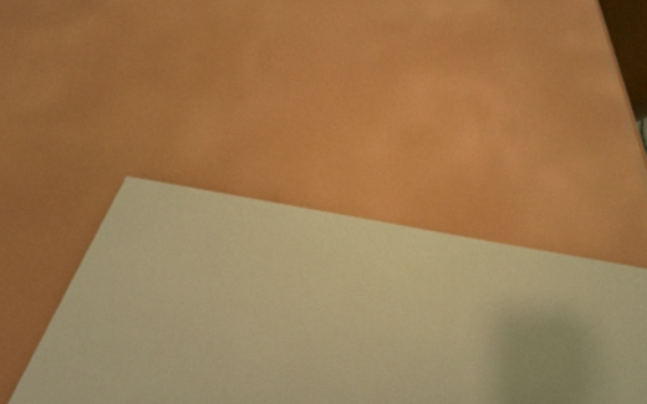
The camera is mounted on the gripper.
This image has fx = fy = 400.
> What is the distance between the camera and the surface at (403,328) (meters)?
0.139 meters.
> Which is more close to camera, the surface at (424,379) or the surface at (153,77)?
The surface at (424,379).
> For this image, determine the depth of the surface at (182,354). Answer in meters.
0.150 meters.
